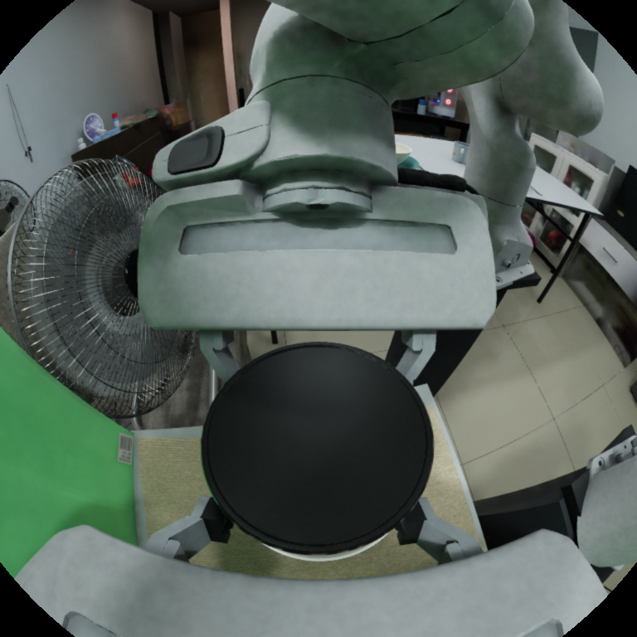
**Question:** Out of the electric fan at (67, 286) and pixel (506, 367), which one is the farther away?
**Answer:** pixel (506, 367)

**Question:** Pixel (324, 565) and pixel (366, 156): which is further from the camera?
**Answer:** pixel (324, 565)

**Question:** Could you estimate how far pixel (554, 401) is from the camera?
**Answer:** about 99.7 cm

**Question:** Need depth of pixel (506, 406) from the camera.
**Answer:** about 101.4 cm

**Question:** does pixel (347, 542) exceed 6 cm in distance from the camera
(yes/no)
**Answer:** yes

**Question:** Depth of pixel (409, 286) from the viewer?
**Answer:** about 12.9 cm

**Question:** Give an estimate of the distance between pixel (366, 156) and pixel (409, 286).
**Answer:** about 6.4 cm

